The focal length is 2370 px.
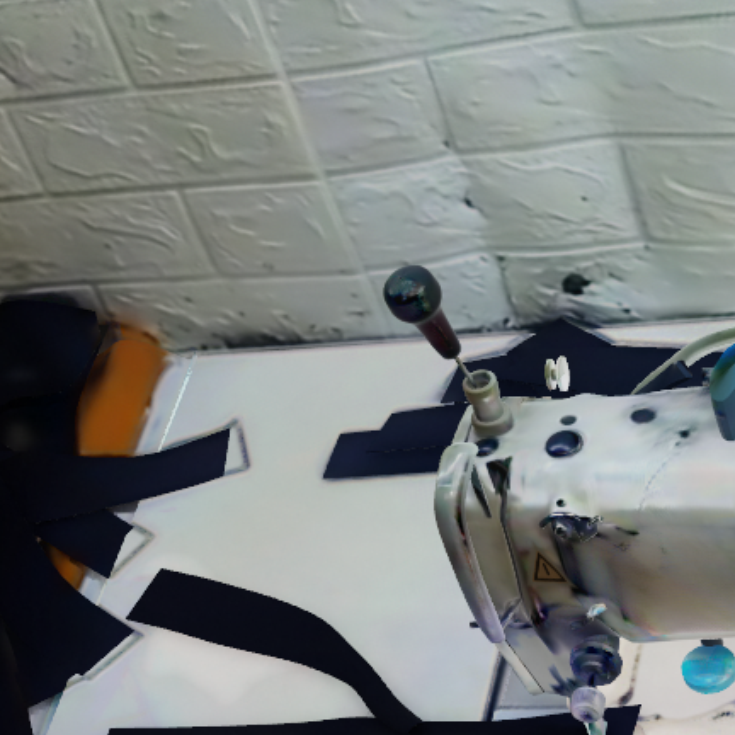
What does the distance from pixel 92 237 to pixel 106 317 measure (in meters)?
0.076

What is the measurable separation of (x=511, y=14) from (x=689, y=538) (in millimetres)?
403

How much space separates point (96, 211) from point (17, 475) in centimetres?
17.5

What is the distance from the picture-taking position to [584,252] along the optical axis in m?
1.428

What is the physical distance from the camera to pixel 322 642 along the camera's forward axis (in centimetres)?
131.0

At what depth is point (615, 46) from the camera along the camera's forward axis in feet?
4.330

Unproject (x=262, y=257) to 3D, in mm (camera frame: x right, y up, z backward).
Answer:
(-66, 69, -1491)

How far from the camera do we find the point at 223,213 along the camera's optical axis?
1.472 metres

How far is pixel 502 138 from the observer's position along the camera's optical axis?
4.531ft

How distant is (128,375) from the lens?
5.029 ft

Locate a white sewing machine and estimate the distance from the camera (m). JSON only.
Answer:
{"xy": [715, 480], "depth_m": 1.016}

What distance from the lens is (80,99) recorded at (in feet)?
4.712

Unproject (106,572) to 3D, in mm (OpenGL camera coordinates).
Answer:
(-155, -122, -1409)

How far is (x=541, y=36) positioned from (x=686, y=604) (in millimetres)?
399

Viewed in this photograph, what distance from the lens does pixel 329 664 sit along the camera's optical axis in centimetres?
129.6
